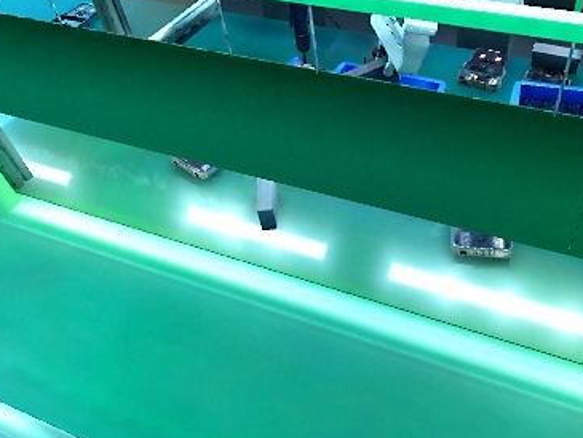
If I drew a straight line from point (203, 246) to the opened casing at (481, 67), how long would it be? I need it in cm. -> 75.1 cm
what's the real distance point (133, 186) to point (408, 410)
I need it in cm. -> 68.1 cm
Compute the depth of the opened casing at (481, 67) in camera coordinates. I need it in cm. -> 117.7 cm
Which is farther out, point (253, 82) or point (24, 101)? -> point (24, 101)
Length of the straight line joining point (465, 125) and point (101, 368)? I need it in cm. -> 64.8 cm
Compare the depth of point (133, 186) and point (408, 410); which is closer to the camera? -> point (408, 410)
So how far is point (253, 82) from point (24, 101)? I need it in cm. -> 41.6 cm
